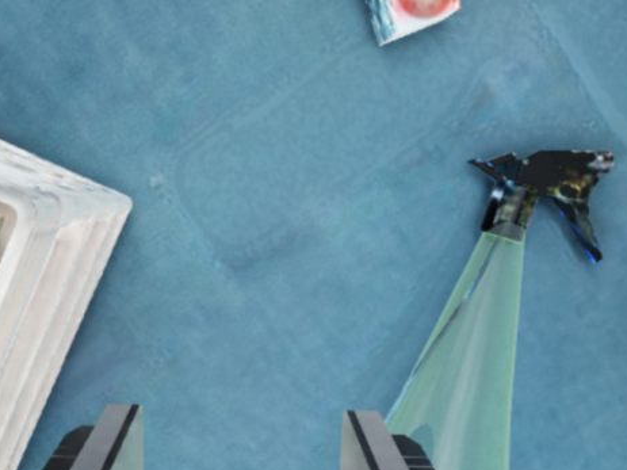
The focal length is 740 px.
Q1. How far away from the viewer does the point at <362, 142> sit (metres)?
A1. Roughly 0.493 metres.

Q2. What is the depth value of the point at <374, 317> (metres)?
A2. Roughly 0.502 metres.

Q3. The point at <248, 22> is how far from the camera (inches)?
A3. Its depth is about 18.8 inches.

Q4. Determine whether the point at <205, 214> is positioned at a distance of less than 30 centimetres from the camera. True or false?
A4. false

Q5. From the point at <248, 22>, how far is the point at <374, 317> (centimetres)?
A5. Best guess: 20.9 centimetres.

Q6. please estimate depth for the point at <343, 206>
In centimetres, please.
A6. That's 49.4 centimetres.

